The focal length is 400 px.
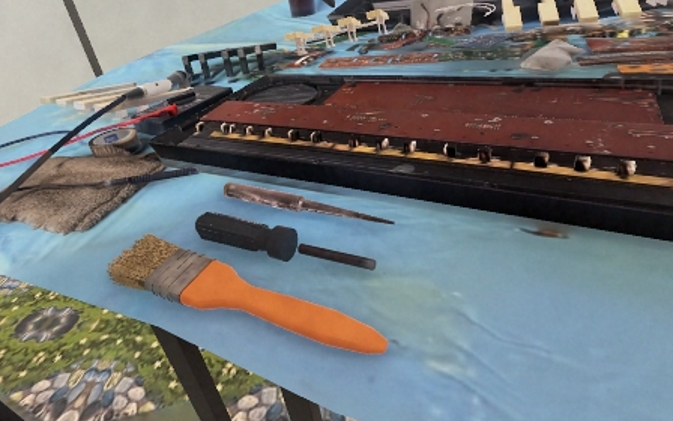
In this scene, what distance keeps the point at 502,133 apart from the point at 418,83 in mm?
187

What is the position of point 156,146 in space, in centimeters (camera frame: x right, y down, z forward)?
(-17.9, -6.3, 38.4)

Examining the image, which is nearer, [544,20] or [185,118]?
[185,118]

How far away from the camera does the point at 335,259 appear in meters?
0.235

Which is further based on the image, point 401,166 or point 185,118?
point 185,118

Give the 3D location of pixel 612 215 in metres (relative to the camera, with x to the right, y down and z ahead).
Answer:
(0.153, 0.002, 0.235)

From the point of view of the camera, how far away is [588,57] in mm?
461

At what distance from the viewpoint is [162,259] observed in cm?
24.8

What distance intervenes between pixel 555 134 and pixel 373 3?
0.740 m

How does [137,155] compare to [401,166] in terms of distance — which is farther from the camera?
[137,155]

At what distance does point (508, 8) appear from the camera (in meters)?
0.557

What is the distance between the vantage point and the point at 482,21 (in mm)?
673

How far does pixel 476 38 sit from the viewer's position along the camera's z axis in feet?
1.728

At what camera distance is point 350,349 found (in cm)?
19.4

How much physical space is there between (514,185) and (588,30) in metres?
0.417

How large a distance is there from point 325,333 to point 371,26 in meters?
0.675

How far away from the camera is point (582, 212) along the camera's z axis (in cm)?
24.1
